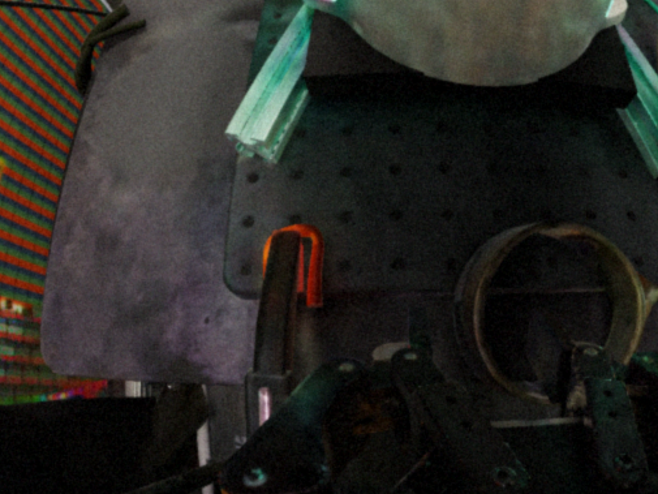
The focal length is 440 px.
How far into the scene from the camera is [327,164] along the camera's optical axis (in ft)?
0.750

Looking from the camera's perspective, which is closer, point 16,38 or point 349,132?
point 349,132

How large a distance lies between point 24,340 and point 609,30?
94.9 cm

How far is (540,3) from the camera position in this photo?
147 millimetres

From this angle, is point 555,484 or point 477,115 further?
point 477,115

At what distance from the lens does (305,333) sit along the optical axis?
0.217 meters

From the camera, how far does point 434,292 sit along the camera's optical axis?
0.671 feet

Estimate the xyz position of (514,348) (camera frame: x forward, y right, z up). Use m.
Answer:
(0.196, 0.090, -0.049)

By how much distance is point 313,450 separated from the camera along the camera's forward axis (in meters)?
0.085

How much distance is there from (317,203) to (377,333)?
71 mm

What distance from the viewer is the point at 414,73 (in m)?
0.197

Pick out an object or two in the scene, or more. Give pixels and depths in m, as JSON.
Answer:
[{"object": "cords", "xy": [87, 52], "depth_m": 0.301}]

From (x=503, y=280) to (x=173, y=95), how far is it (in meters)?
0.242

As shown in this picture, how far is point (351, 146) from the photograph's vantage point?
23.0cm

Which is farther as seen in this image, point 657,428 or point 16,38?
point 16,38

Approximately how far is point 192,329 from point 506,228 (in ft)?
0.564

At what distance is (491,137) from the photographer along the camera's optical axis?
218 millimetres

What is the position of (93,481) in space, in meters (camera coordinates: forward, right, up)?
(0.692, -0.482, -0.437)
